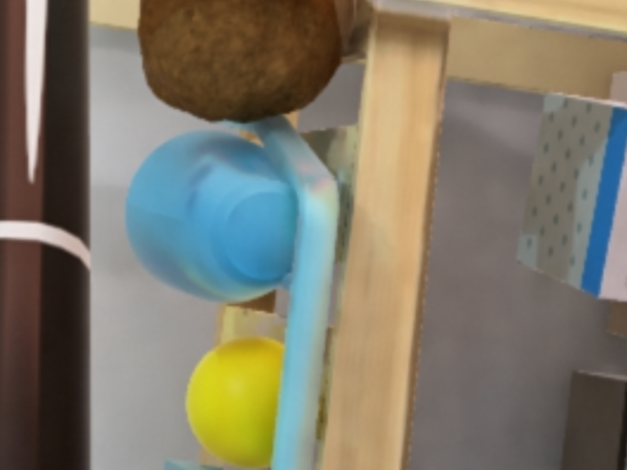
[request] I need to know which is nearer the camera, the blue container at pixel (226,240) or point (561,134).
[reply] The blue container at pixel (226,240)
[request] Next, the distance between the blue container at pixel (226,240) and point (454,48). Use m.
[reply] 0.433 meters
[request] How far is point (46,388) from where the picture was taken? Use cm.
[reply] 16.7 centimeters
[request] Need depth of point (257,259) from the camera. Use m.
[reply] 1.075 meters
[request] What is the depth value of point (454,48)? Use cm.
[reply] 144.1 centimeters
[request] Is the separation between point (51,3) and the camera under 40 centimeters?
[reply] Yes
